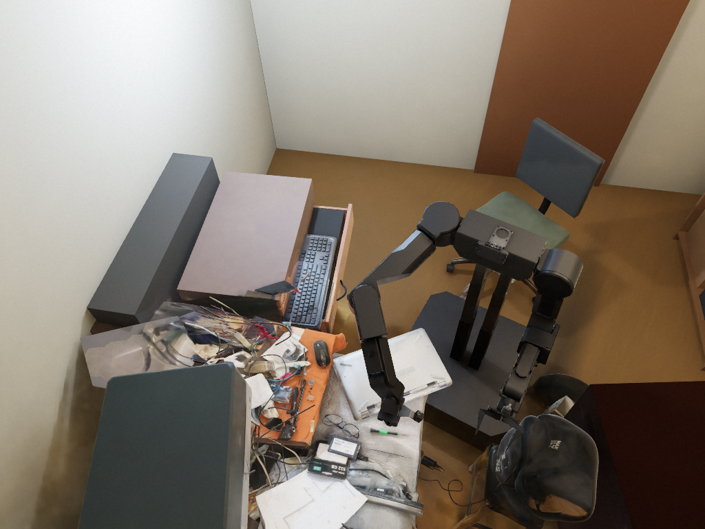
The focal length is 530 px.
> Does the point at (535, 332) lie farther from the camera than the office chair seen at (550, 176)?
A: Yes B: No
B: No
> From where this photo was taken, how far away is the black backpack seen at (543, 487)?
A: 0.93 m B: 1.71 m
B: 1.71 m
> Compute the depth of the black computer mouse seen at (321, 361) in camera coordinates.
A: 1.86 m B: 3.52 m
A: 1.86 m
> In this image, which is closer: the white paper seen at (306, 502) or the point at (131, 88)?
A: the point at (131, 88) B: the white paper seen at (306, 502)
B: the white paper seen at (306, 502)
> I need to know: is the point at (552, 501) over 1.2 m from the camera?
A: No B: Yes
B: Yes
> camera to the point at (423, 346) distance pls
A: 3.72 m B: 2.00 m
B: 2.00 m
